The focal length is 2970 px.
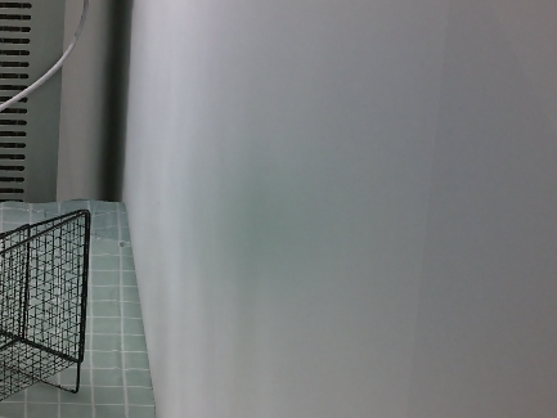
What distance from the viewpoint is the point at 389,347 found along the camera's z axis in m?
1.878

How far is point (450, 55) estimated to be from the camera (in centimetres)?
169.4

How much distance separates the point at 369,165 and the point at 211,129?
3.305 feet

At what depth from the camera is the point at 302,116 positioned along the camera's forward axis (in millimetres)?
2304

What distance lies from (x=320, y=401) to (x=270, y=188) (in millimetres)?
361

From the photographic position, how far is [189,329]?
3.137 meters

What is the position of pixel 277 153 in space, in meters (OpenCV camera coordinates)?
(-0.001, -0.046, 2.454)

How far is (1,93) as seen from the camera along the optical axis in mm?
4008

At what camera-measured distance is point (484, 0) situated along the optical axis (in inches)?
63.03

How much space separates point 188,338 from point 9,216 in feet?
2.922

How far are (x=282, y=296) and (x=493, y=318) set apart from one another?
85.1cm

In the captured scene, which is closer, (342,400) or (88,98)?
(342,400)

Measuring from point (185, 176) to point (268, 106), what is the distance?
0.708 meters

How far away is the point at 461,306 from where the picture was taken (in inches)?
64.71

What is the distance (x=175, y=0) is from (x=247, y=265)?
0.815m

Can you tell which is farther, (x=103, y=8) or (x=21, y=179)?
(x=103, y=8)

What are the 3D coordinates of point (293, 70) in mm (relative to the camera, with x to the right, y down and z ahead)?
(12, -111, 2364)

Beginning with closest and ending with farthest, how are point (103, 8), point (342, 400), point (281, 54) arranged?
point (342, 400) → point (281, 54) → point (103, 8)

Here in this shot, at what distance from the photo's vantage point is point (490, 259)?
1.566m

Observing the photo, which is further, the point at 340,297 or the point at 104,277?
the point at 104,277

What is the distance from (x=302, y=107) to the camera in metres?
2.306

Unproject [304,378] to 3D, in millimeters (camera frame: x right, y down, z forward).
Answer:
(20, 129, 2259)

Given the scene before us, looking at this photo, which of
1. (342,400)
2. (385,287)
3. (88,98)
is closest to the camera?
(385,287)
